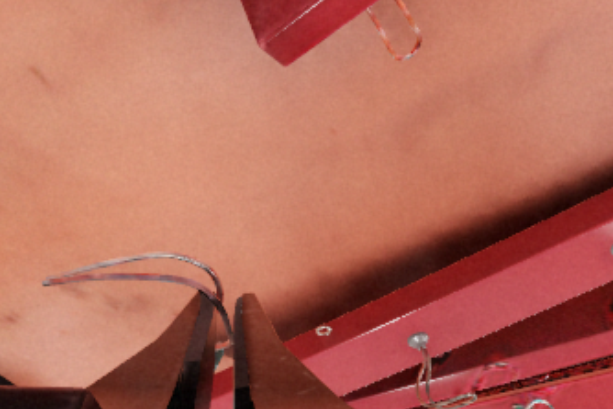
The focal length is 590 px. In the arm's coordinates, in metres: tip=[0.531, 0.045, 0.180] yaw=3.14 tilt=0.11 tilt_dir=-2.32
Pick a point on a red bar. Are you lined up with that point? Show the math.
Red bar: at (575, 244)
Going straight down, the gripper lands at: (218, 76)
Error right in the picture ~ 0.146 m
Error up in the picture ~ -0.056 m
Picture right, in the arm's axes = (cos(yaw), sin(yaw)) = (cos(3.14), sin(3.14)) = (-1.000, 0.002)
Picture up, in the arm's axes = (-sin(yaw), cos(yaw)) = (-0.002, -1.000)
Move = error right * picture right + error up * picture up = 0.146 * (-1.000, 0.002) + (-0.056) * (-0.002, -1.000) = (-0.146, 0.056) m
Target = tip + move = (0.531, 0.045) + (-0.146, 0.056) = (0.385, 0.101) m
Distance to move = sqrt((-0.146)**2 + 0.056**2) = 0.156 m
Lined up (within 0.02 m)? 0.156 >= 0.02, so no
